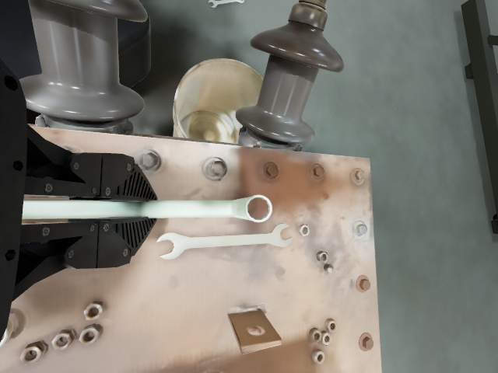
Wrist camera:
Along the approach axis only, how far from the fingertips to the silver open end wrench located at column 179, row 245, in cm? No need to be exact.
6 centimetres.
What's the distance between the gripper's fingertips and the dark brown insulator located at column 304, row 27, in cm? No need to be exact.
28 centimetres.
Test item: indicate whether the silver open end wrench located at column 179, row 245 is located left or right of the gripper.
Right.
need to line the fingers up with the hex nut located at column 95, row 304, which way, left or right?
Left.
